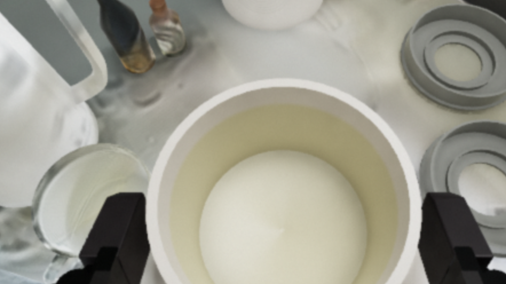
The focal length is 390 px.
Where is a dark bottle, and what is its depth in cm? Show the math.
Position in the image: (137, 45)
Opposite edges: (105, 36), (138, 20)
Apparent size = √((138 - 105)² + (36 - 20)²) = 37 px
Actual size ≈ 3.6 cm
Distance from the camera = focal length × actual size / apparent size = 390 × 3.6 / 37 = 37.9 cm
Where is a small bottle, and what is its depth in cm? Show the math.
Position in the image: (171, 23)
Opposite edges: (152, 31), (180, 21)
Apparent size = √((180 - 152)² + (31 - 21)²) = 30 px
Actual size ≈ 3.1 cm
Distance from the camera = focal length × actual size / apparent size = 390 × 3.1 / 30 = 40.3 cm
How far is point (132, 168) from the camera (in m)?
0.353
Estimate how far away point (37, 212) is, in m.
0.297
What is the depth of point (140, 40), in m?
0.400
